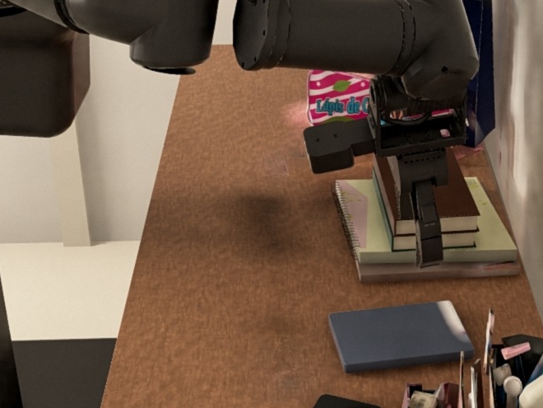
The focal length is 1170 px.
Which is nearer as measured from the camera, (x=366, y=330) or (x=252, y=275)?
(x=366, y=330)

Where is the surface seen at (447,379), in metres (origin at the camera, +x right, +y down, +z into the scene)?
(0.194, 0.193, 1.304)

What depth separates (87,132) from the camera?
293.6 cm

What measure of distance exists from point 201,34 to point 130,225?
6.676 ft

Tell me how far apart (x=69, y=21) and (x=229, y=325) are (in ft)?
1.515

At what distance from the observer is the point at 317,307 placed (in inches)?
56.63

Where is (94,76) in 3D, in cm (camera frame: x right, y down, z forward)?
(-43.5, -31.3, 286.2)

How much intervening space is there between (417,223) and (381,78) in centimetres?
19.2

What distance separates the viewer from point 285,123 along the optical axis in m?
1.911

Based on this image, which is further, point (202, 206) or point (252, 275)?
point (202, 206)

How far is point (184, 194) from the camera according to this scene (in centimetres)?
170.6

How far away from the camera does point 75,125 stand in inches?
114.23

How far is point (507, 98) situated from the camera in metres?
1.774

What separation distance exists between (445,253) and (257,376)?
1.035 ft

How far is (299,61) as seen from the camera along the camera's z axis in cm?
107.1

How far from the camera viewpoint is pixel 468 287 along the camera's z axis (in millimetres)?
1464

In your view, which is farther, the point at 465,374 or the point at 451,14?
the point at 465,374
